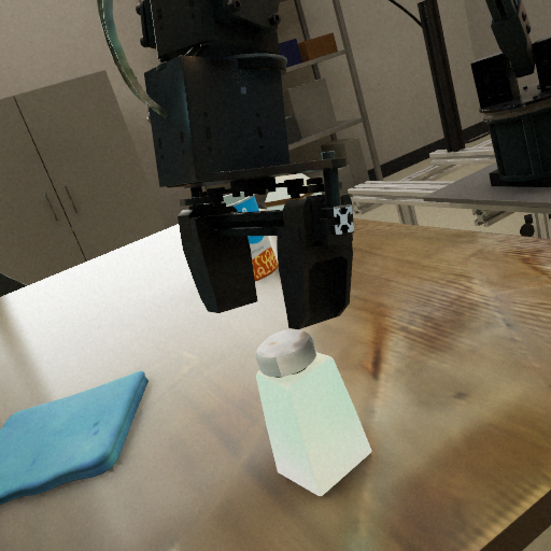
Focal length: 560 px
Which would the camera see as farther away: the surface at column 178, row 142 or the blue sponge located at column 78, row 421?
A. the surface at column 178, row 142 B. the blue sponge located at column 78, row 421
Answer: B. the blue sponge located at column 78, row 421
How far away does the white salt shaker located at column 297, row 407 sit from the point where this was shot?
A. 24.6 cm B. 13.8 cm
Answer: A. 24.6 cm
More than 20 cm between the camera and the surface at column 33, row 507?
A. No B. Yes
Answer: B. Yes
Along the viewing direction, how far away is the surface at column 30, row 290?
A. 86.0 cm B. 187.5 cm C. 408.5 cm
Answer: A. 86.0 cm
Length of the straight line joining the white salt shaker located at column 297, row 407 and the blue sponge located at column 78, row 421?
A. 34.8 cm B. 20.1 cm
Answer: B. 20.1 cm
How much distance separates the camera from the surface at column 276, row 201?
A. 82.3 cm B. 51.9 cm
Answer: B. 51.9 cm
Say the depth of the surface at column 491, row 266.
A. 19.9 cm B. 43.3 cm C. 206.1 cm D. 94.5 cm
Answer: B. 43.3 cm
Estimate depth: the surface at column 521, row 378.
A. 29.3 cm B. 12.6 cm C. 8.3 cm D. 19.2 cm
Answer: A. 29.3 cm
